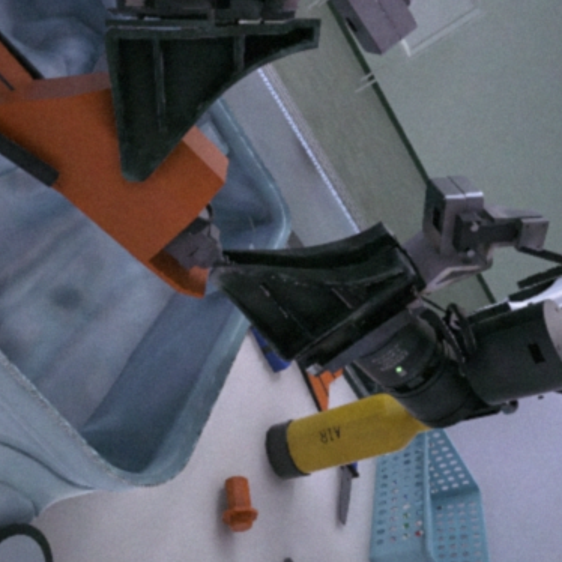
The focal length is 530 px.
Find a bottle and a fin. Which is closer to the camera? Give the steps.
Bottle: pixel (295, 442), depth ~ 57.7 cm
Fin: pixel (35, 123), depth ~ 29.0 cm
Compare the depths: 29.0 < 57.7
Answer: fin
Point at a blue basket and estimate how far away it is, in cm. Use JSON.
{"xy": [410, 475], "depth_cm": 75.3}
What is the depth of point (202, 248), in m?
0.34
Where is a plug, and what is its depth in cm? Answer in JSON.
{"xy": [236, 492], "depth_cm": 49.5}
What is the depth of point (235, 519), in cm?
48.0
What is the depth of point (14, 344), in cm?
36.7
